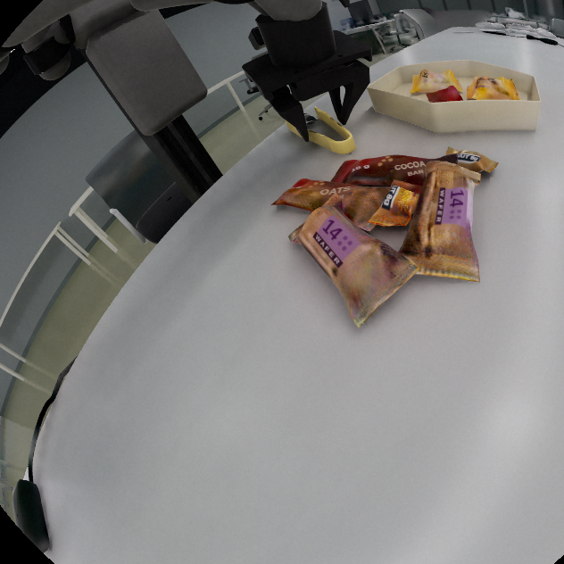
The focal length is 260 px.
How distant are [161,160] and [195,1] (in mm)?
630

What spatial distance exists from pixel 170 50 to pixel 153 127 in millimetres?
181

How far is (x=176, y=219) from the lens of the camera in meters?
1.09

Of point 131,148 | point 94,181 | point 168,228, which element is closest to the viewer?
point 168,228

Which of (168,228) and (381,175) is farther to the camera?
(168,228)

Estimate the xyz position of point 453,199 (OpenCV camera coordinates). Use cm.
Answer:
(9.2, -4.5, 11.5)

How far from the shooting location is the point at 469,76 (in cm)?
22.9

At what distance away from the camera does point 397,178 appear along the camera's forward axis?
0.518 ft

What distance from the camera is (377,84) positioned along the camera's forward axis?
24.6 cm

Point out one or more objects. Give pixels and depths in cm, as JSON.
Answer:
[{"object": "gold wrapped candy", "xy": [403, 200], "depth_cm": 13.8}]

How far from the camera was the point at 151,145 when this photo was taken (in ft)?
1.93

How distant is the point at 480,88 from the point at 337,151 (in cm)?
19.5

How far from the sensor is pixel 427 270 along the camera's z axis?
0.12 meters

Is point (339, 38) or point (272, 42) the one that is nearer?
point (272, 42)

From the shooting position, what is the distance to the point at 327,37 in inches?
5.30

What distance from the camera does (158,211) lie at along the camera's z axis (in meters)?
1.21

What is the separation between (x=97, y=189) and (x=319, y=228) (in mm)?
1562

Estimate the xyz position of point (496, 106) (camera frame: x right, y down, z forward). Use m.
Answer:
(0.182, -0.153, 0.135)
